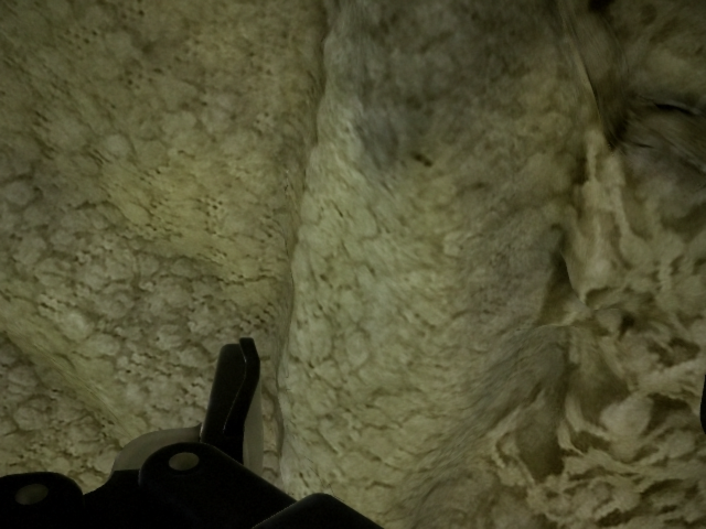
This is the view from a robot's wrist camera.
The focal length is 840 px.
How far away from the viewer does the spot at pixel (7, 198) sit? Use a full sentence. The distance between the lens and the spot at pixel (7, 198) is 11.1 inches.
For the log: distance between the spot at pixel (484, 445) and the spot at pixel (213, 248)? Use a full sentence. The vector from the spot at pixel (484, 445) to the spot at pixel (213, 248) has a length of 4.6 inches.
distance camera the spot at pixel (213, 248)
Use a full sentence. The spot at pixel (213, 248) appears at a camera distance of 11.5 inches.
distance the spot at pixel (566, 345) and the spot at pixel (162, 180)
Use a full sentence. Measured in 3D, the distance from the spot at pixel (566, 345) to the spot at pixel (162, 180) is 5.9 inches.
Any idea how far the spot at pixel (260, 279) is from the spot at pixel (457, 73)? Use a full sentence. The distance separating the spot at pixel (260, 279) and the spot at pixel (457, 73) is roughly 5.1 inches.
Compute the depth of the spot at pixel (566, 345) in camera coordinates. Use a full sentence. The spot at pixel (566, 345) appears at a camera distance of 11.6 inches.
Please tell me the depth of the spot at pixel (260, 279) as seen from the camera. Use a full sentence. The spot at pixel (260, 279) sits 11.9 inches from the camera.
Say the depth of the spot at pixel (484, 445). Use a full sentence. The distance from the camera to the spot at pixel (484, 445) comes out to 11.4 inches.
